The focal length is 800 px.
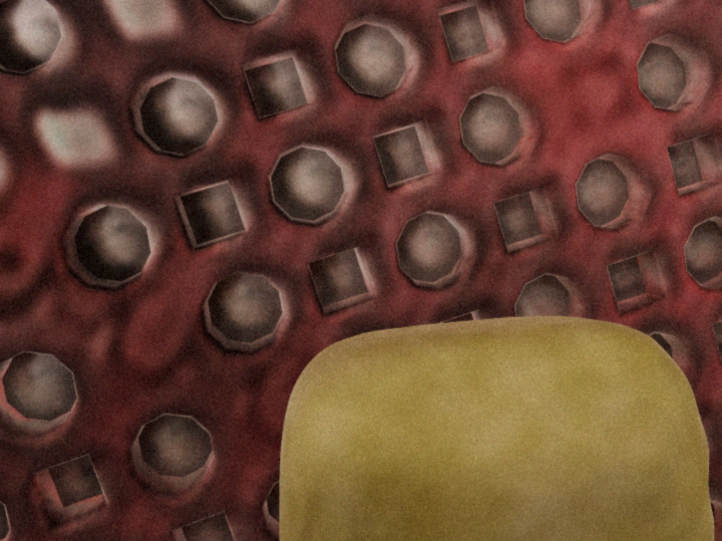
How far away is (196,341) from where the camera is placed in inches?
5.04

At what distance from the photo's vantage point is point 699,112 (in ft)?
0.44

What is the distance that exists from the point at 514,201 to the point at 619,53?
0.03 m

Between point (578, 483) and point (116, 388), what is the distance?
7.5cm

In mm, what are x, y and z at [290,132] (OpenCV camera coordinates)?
(-11, -22, 127)

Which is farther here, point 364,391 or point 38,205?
point 38,205

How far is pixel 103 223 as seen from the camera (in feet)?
0.43

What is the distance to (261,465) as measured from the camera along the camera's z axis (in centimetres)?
13.1

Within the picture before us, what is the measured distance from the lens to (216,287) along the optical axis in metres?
0.14

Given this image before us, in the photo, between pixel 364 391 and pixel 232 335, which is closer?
pixel 364 391

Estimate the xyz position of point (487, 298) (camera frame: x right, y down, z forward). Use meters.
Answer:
(0.021, 0.005, 0.133)

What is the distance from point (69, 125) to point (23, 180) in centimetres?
1.1

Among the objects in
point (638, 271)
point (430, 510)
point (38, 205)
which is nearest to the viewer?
point (430, 510)

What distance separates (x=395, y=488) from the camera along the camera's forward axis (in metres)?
0.08

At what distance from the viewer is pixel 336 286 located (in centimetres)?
13.8

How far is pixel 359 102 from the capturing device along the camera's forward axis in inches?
5.02

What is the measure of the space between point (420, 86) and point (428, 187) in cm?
1.6

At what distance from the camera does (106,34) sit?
0.12m

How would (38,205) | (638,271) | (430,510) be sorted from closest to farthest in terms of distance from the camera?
(430,510)
(38,205)
(638,271)

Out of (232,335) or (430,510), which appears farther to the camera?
(232,335)

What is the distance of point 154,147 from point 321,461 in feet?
0.21

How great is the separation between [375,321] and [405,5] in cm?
5.1

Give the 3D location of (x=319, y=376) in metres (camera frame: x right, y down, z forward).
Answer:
(-0.004, 0.011, 0.085)
